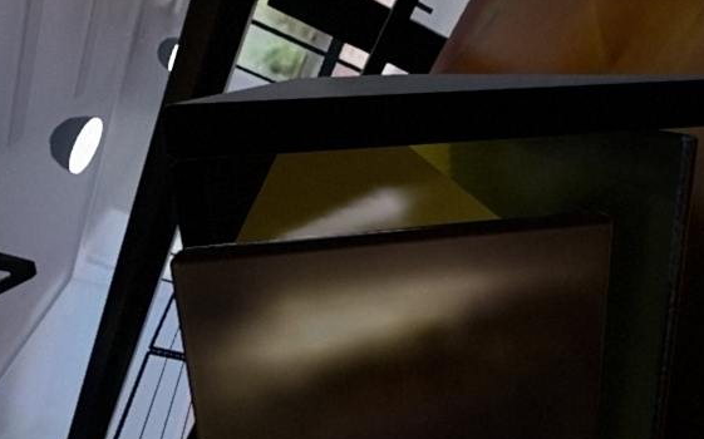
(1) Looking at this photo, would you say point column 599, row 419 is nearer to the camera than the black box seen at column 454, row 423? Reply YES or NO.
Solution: NO
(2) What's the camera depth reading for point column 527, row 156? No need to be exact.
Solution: 8 centimeters
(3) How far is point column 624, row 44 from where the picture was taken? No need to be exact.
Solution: 22 centimeters
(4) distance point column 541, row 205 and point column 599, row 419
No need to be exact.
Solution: 3 centimeters
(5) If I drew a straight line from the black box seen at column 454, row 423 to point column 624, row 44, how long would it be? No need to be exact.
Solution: 26 centimeters
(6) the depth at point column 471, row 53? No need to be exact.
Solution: 41 centimeters
